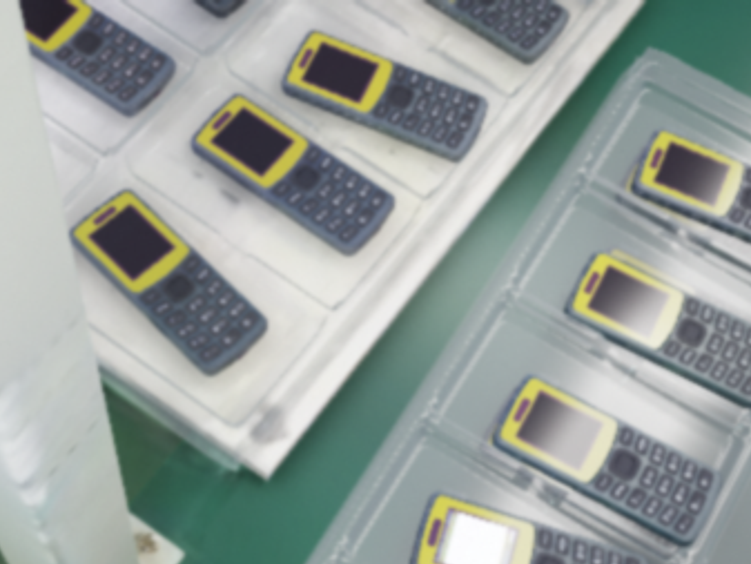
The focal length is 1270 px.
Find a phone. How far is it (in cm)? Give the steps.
Position in the image: (272, 148)
Opposite edges: (211, 116), (378, 230)
Span in the image = √((378 − 211)² + (230 − 116)²) = 202 px
Real span ≈ 12.3 cm
Distance from the camera = focal length × real span ÷ span in the image = 1270 × 12.3 ÷ 202 = 77.3 cm
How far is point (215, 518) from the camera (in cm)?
69.3
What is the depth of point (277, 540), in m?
0.690
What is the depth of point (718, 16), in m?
0.849
